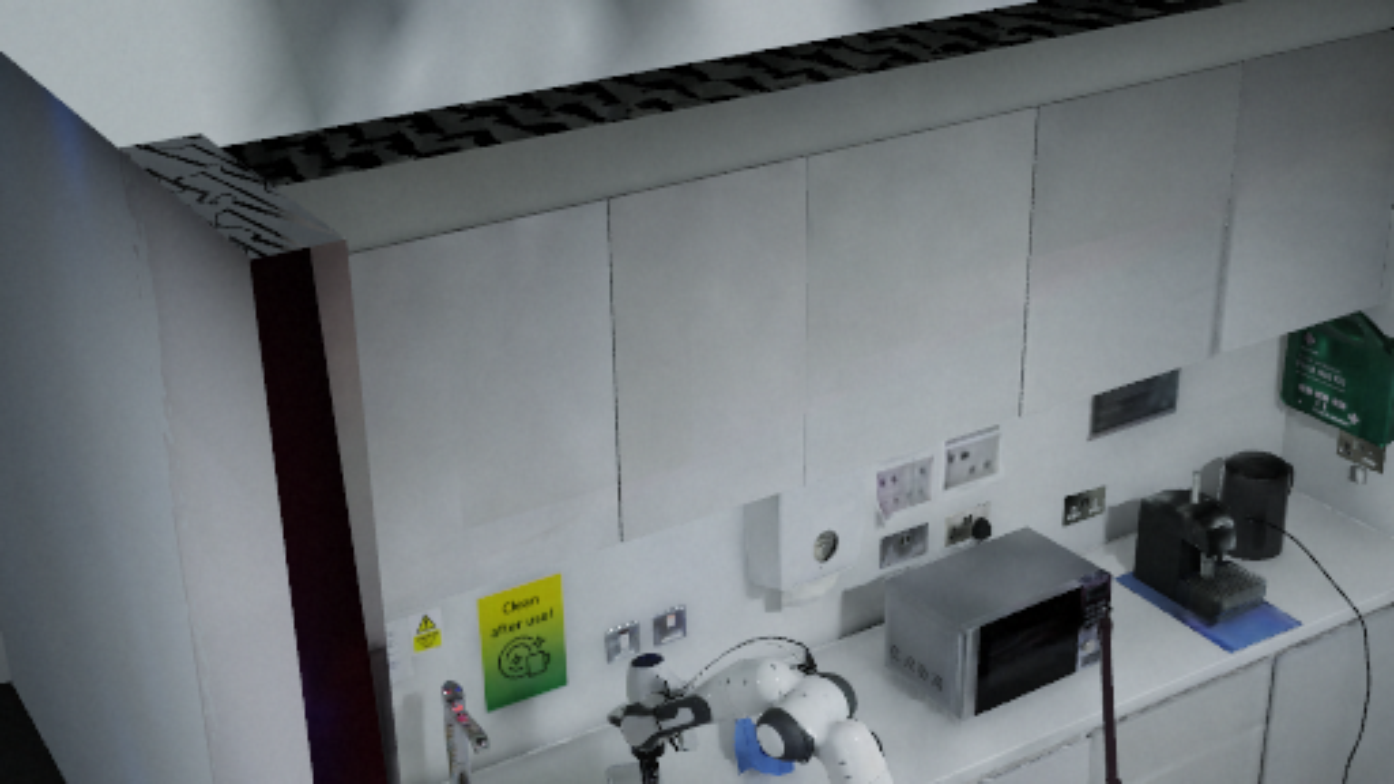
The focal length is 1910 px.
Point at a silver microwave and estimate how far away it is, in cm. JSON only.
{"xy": [992, 616], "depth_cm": 427.2}
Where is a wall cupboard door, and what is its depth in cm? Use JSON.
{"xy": [703, 276], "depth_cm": 370.9}
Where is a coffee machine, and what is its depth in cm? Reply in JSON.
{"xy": [1169, 526], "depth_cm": 474.9}
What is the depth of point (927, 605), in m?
4.325
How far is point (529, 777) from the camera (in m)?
4.189
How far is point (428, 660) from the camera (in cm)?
403.1
